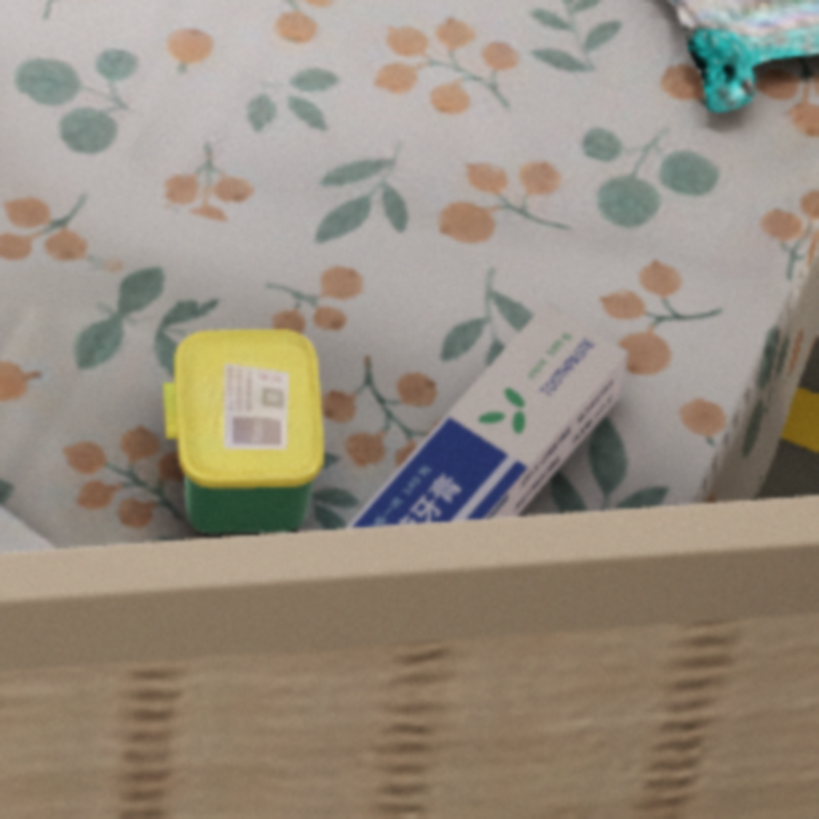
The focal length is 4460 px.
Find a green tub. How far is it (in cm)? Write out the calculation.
Pixel: (274, 501)
Edges: (187, 504), (307, 504)
Apparent span = 307 - 187 = 120 px
Real span ≈ 6.1 cm
Depth = focal length · real span / apparent span = 4460 · 6.1 / 120 = 226.7 cm
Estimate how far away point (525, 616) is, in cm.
110.9
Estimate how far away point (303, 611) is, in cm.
109.9
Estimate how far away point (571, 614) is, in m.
1.11
